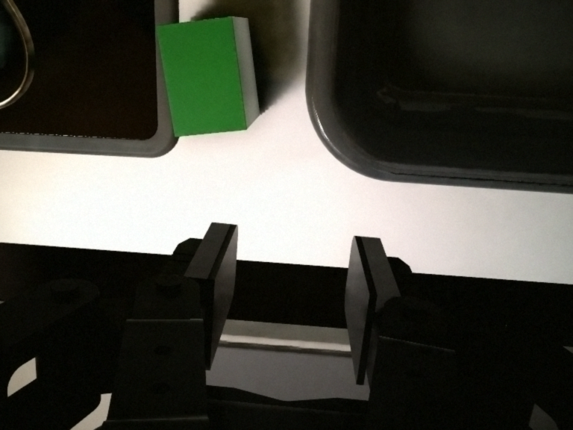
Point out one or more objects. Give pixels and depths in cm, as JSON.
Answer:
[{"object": "green block", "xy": [216, 49], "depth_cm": 20.1}]

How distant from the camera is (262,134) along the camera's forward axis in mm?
245

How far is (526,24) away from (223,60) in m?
0.159

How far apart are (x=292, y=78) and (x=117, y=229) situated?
0.102 meters

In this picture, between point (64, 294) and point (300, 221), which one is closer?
point (64, 294)

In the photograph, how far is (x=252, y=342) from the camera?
16.31 inches

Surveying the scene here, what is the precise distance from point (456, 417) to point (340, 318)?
81.7 centimetres

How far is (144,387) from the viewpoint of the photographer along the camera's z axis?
0.077 metres

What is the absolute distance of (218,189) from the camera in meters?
0.254

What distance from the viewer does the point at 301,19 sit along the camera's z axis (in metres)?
0.230

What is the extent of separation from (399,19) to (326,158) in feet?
0.287

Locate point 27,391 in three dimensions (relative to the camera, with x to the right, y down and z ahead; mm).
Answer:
(-49, 33, 112)

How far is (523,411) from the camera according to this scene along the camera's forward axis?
0.355 ft

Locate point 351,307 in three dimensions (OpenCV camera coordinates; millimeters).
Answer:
(16, 23, 147)

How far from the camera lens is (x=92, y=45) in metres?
0.236

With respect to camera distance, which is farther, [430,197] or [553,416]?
[430,197]

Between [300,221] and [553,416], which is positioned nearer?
[553,416]

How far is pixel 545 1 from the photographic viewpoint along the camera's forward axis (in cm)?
27.4
